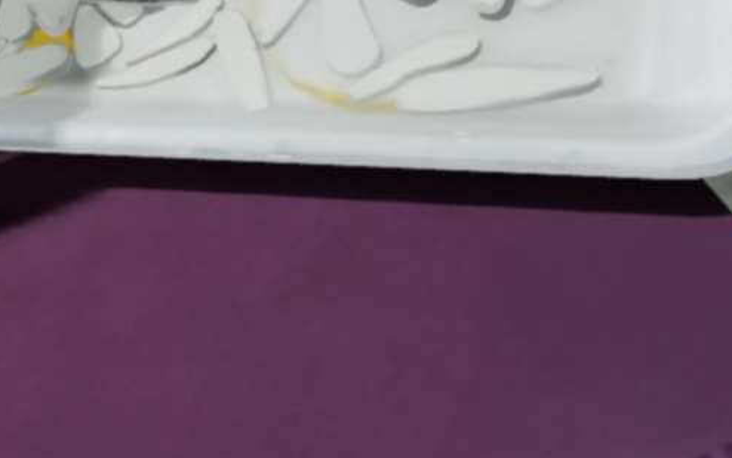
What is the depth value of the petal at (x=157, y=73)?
282 mm
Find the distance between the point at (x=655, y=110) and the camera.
228 mm
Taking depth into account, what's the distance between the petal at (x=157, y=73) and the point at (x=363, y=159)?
88 mm
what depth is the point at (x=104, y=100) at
284 mm
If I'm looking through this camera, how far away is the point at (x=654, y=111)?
228 mm
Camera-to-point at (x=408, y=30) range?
269 mm
